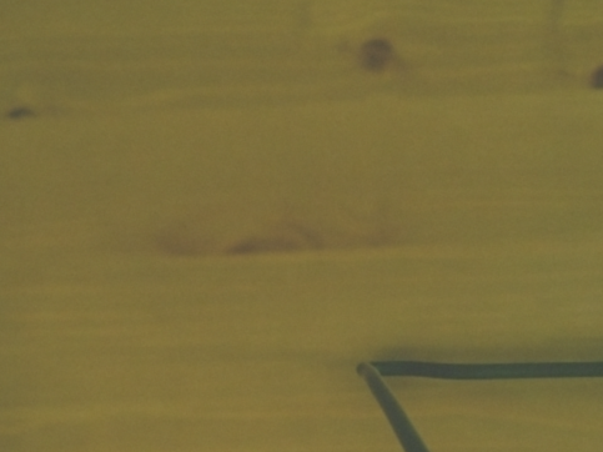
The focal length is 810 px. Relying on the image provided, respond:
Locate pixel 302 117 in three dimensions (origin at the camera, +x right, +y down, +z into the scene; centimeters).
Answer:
(0.0, -3.4, 26.0)

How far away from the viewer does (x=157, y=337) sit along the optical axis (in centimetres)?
25.0

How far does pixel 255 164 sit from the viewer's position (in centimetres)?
25.8

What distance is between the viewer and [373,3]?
265mm

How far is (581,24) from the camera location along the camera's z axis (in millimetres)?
269

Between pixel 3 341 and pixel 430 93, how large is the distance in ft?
0.51

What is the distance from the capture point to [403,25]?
26.5 centimetres

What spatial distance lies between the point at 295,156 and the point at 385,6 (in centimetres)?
5.7

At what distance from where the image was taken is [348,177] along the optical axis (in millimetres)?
259

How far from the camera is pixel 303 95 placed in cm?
26.1

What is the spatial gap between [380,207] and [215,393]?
79 mm

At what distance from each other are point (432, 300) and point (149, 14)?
5.05 inches

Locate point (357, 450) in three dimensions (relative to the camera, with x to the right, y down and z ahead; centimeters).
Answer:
(1.8, 7.1, 25.2)

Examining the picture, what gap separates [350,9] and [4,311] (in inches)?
5.74

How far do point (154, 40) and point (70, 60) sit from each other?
0.03m

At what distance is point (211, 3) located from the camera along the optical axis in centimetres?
26.2

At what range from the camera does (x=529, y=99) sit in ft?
0.87

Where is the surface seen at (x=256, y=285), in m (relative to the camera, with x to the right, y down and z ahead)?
(-0.014, 0.019, 0.254)
